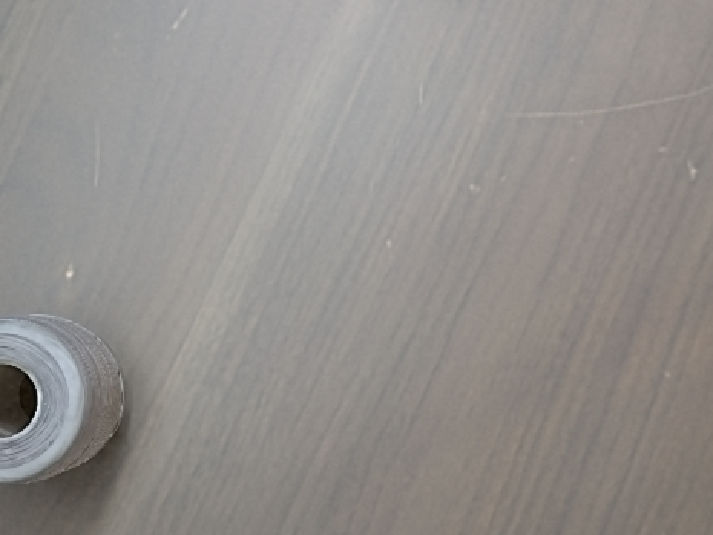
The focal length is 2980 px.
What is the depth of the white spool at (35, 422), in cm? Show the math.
Physical span ~ 5.1 cm
Edge pixels: (35, 314), (35, 482)
Span in pixels = 482 - 314 = 168 px
Distance = focal length * physical span / span in pixels = 2980 * 5.1 / 168 = 90.5 cm
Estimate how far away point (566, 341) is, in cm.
100.1
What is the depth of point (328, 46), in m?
1.007
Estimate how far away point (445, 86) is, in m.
1.008
